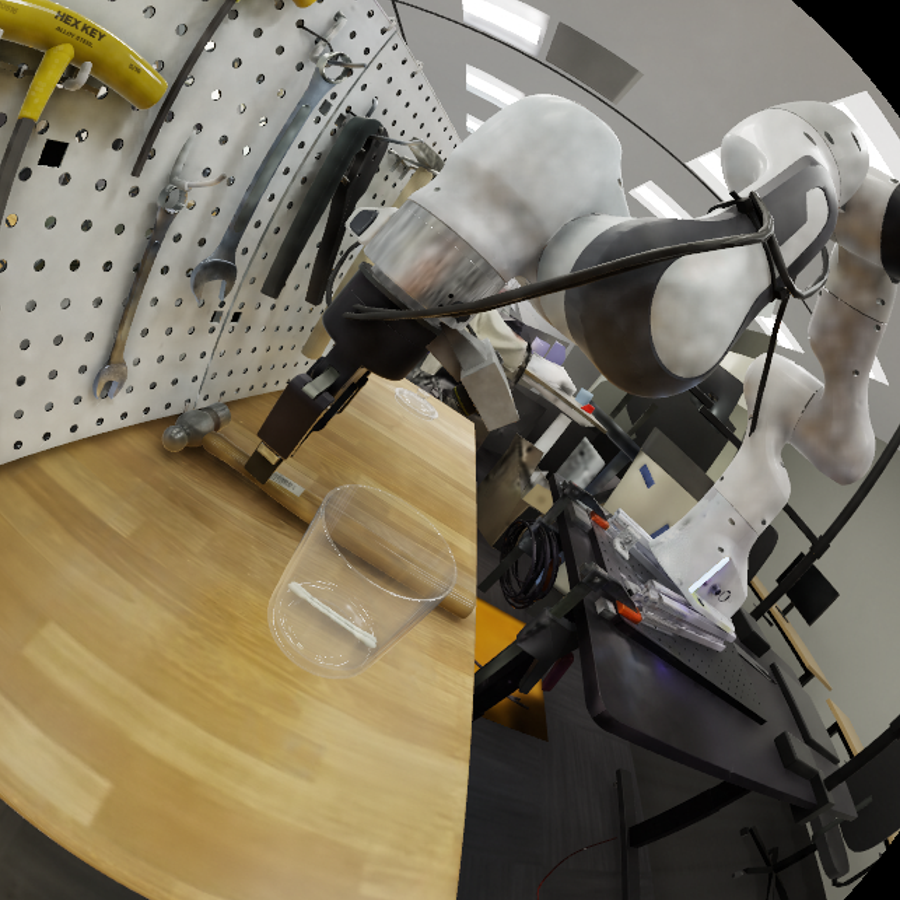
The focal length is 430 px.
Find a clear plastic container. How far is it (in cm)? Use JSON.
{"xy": [366, 550], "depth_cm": 29.3}
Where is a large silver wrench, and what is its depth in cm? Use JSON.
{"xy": [221, 269], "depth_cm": 26.1}
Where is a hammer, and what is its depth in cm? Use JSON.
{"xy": [177, 437], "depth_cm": 31.3}
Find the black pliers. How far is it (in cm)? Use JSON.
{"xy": [346, 168], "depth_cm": 29.3}
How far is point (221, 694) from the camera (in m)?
0.200
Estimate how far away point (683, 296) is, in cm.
15.2
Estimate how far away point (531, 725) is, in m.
1.276
